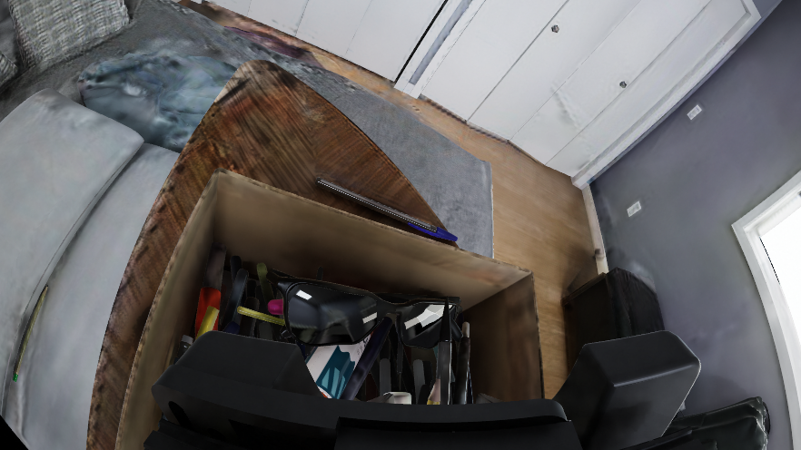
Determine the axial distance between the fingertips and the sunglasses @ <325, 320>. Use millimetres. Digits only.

33

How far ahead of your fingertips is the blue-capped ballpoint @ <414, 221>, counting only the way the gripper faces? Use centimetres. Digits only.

19.5

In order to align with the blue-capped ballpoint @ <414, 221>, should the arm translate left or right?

left

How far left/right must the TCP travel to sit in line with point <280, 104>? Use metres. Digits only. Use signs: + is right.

-0.160

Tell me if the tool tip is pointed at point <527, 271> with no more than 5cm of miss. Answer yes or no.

No

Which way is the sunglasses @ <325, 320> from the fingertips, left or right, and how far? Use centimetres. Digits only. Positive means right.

-5.7

